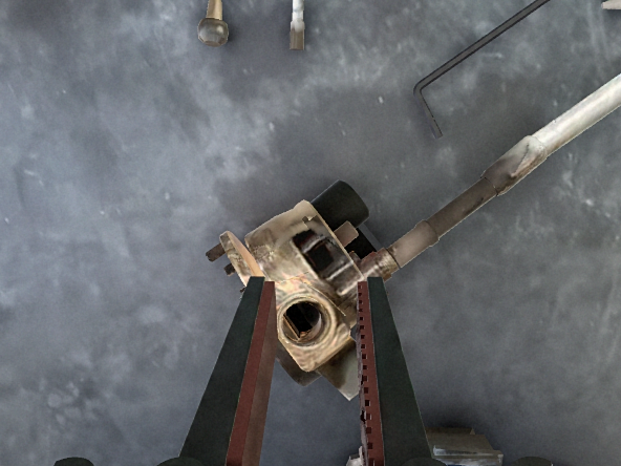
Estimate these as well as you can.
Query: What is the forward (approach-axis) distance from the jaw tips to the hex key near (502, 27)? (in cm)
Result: 12.0 cm
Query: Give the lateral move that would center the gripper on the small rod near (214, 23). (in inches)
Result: 1.8 in to the left
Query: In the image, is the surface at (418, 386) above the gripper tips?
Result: No
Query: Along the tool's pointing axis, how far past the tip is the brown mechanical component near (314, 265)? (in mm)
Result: 37 mm
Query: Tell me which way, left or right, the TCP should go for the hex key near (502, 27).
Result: Right
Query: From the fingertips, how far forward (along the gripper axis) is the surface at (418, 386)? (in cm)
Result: 6.5 cm
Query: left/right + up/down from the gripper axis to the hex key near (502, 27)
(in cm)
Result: 7.9 cm to the right / 6.8 cm up
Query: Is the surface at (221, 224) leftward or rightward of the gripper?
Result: Left
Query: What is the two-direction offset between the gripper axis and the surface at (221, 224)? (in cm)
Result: 4.6 cm to the left / 1.2 cm down
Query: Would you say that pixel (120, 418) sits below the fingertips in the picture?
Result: Yes
